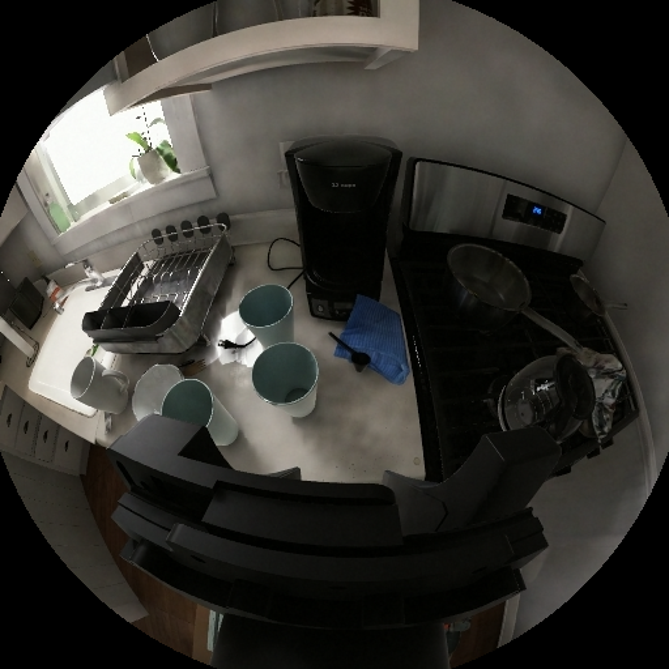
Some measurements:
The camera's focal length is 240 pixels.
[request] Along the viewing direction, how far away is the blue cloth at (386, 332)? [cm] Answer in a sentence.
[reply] It's roughly 48.8cm from the lens.
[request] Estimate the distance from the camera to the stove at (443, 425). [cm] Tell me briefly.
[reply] Depth: 34.5cm.
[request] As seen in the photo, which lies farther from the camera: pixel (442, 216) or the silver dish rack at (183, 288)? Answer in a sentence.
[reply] The silver dish rack at (183, 288) is further.
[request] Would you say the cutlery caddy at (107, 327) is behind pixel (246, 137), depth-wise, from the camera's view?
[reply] no
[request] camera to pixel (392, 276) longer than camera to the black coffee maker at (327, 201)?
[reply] yes
